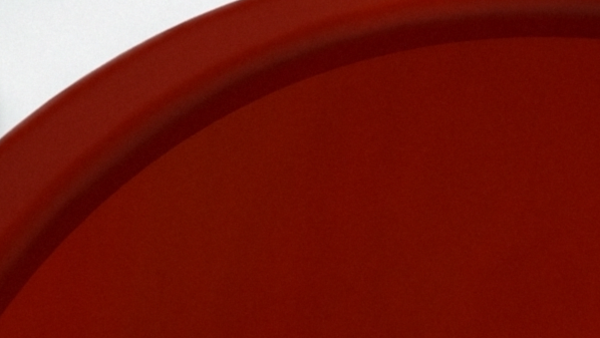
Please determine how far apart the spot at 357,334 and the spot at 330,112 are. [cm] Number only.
3.1

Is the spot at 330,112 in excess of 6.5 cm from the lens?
yes

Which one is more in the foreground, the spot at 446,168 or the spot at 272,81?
spot at 272,81

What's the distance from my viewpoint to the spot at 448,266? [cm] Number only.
15.1

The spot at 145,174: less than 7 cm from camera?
no

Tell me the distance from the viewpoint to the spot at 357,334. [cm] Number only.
14.9

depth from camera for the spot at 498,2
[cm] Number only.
13.3

